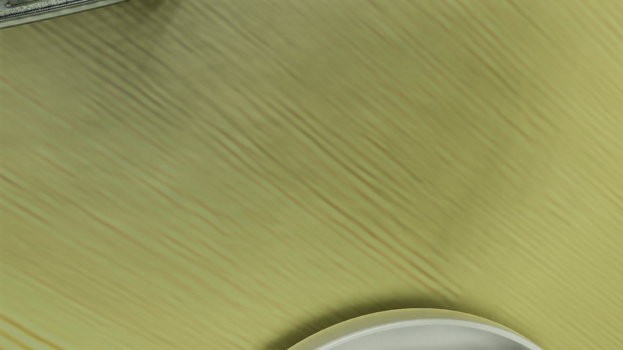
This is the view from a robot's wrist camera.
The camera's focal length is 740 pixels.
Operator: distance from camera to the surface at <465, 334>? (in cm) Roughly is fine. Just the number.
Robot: 37
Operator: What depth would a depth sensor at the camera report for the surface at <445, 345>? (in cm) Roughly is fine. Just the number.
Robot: 37
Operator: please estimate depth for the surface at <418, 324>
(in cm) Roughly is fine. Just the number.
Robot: 33
